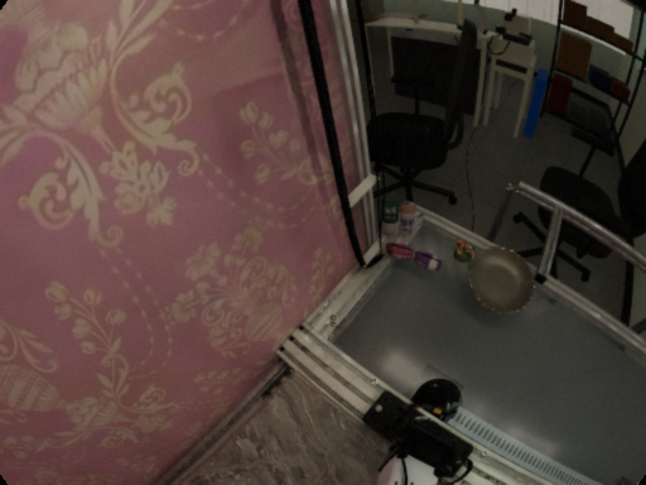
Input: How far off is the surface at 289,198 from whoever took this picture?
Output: From the lens, the surface at 289,198 is about 36.1 cm away.
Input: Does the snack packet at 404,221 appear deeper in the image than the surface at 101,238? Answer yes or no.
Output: Yes
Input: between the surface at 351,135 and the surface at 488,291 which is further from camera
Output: Comparing the surface at 351,135 with the surface at 488,291, the object at greater depth is the surface at 488,291.
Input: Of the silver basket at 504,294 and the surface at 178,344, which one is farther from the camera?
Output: Between the surface at 178,344 and the silver basket at 504,294, the greater distance from the camera belongs to the silver basket at 504,294.
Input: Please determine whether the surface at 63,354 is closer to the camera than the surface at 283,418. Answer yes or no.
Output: Yes
